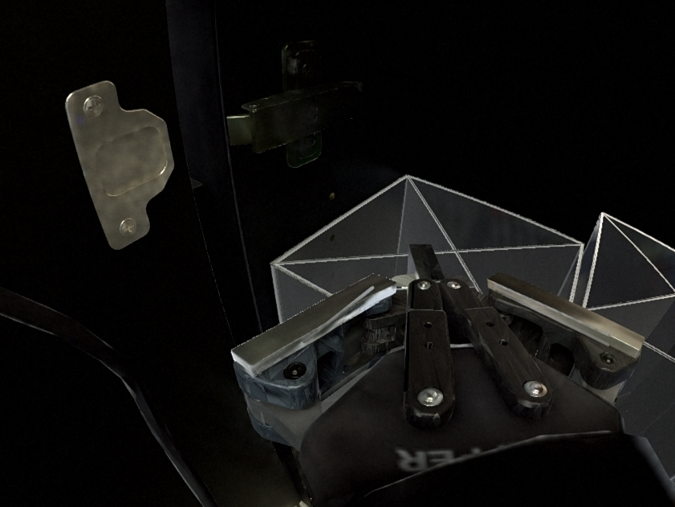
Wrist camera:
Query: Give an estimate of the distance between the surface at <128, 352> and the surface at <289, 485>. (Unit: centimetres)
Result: Estimated: 33.0 cm.
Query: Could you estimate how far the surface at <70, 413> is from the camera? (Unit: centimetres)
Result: Roughly 11.6 cm.
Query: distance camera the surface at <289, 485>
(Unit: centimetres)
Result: 36.4 cm from the camera.
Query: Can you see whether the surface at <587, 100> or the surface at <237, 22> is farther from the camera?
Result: The surface at <587, 100>, by depth.
